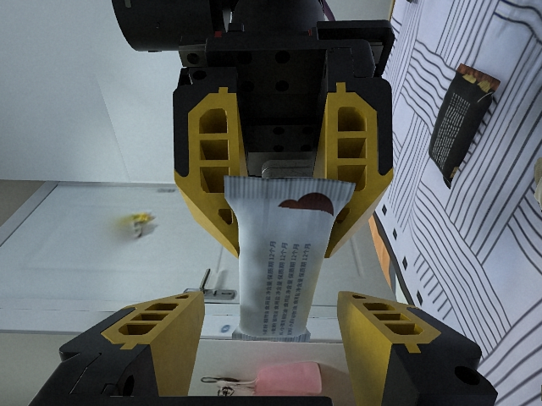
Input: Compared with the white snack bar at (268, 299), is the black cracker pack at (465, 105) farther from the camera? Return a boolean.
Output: true
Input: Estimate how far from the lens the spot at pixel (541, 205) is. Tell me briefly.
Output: Maybe 18.1 cm.
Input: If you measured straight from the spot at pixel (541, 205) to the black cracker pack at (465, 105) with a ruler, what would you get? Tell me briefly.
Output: ~13.9 cm
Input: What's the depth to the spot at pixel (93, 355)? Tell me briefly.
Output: It's 8.5 cm away.
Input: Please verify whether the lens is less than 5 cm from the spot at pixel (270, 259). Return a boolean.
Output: false
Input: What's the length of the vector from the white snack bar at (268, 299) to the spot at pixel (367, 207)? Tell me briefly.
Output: Just about 5.6 cm.
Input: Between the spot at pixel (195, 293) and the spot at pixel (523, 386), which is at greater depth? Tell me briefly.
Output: The spot at pixel (523, 386) is further away.
